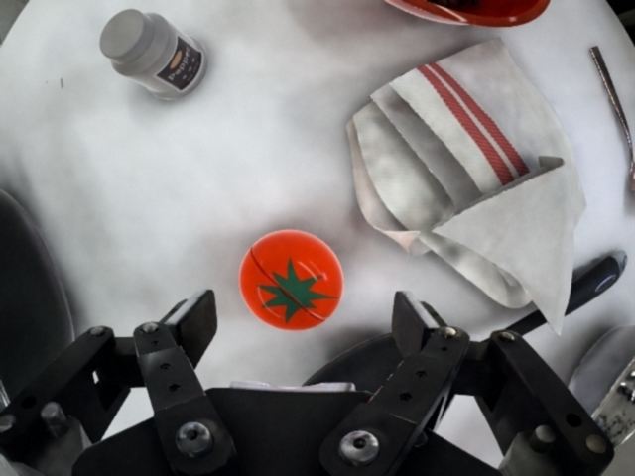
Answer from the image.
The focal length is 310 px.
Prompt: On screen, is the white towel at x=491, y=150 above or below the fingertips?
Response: Above

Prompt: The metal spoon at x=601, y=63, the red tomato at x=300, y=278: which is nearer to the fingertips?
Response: The red tomato

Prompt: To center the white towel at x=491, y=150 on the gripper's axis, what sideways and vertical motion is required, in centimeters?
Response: 9.5 centimetres right; 7.5 centimetres up

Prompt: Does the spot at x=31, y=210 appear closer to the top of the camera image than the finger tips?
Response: Yes

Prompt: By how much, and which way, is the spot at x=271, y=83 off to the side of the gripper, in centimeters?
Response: 2.3 centimetres left

